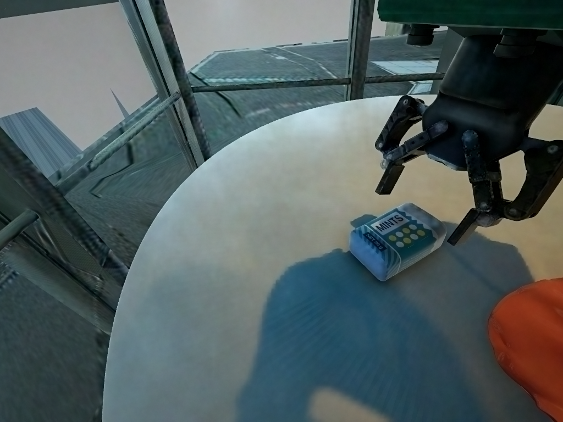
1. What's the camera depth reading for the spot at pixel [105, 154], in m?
0.88 metres
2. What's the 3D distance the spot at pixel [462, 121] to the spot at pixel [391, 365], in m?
0.22 metres
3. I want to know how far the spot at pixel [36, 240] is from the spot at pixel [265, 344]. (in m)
0.91 metres
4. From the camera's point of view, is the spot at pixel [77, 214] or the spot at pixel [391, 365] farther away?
The spot at pixel [77, 214]
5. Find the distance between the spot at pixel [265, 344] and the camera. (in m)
0.24 metres
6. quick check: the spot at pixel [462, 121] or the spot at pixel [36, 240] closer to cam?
The spot at pixel [462, 121]
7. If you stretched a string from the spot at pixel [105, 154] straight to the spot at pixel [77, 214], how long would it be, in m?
0.25 metres
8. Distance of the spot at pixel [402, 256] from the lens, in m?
0.26 metres
